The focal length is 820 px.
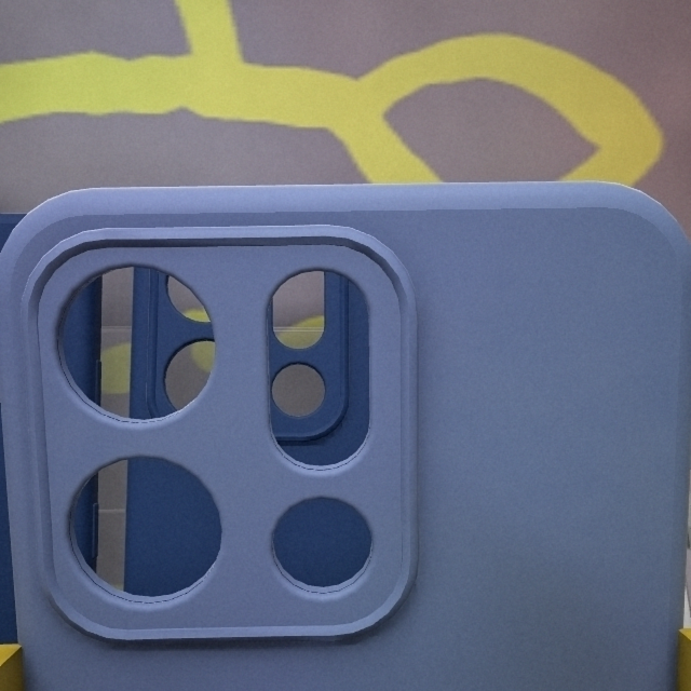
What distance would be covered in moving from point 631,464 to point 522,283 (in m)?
0.022

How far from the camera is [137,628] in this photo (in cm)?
8.6

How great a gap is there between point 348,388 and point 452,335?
0.262 feet

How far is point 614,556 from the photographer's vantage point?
87 millimetres

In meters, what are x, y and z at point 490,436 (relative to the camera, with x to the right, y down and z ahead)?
(0.015, 0.009, 0.085)

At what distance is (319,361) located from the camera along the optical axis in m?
0.163

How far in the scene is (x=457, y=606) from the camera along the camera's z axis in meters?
0.087

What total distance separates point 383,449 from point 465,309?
0.054ft

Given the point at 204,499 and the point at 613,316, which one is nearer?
the point at 613,316

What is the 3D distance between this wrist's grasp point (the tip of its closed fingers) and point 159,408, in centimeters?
7.9

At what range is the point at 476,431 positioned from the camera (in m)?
0.085

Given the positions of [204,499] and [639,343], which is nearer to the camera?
[639,343]

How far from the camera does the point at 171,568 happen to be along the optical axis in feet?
0.513

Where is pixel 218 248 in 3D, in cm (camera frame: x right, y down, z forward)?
(-1.3, -1.0, 8.1)

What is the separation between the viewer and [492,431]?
0.278ft

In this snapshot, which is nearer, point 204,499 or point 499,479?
point 499,479

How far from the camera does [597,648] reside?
0.088m

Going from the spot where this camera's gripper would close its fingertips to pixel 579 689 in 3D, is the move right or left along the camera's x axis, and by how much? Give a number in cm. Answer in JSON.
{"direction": "right", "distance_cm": 2.5}

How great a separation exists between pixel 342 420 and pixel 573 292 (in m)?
0.085

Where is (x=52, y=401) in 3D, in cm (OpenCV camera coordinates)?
(-3.0, 0.6, 8.3)

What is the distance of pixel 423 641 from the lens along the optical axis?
0.088m

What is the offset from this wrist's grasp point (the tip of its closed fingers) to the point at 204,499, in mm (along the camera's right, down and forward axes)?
(-28, -8, 65)

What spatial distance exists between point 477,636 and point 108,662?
4.0 cm
